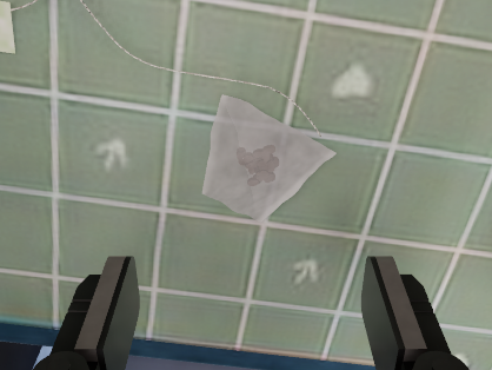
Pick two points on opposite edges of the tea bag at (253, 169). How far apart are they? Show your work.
Physical size: about 4.3 cm
Endpoints: (231, 209), (280, 122)
Size in pixels = sqrt((280 - 231)^2 + (209 - 122)^2) = 100 px
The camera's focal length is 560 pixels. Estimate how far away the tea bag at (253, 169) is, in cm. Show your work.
Depth = focal length * physical size / size in pixels = 560 * 4.3 / 100 = 24.1 cm
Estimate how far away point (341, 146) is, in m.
0.246
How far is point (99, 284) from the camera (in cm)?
14.7
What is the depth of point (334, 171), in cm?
25.2
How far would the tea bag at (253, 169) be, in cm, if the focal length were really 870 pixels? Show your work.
Depth = focal length * physical size / size in pixels = 870 * 4.3 / 100 = 37.4 cm
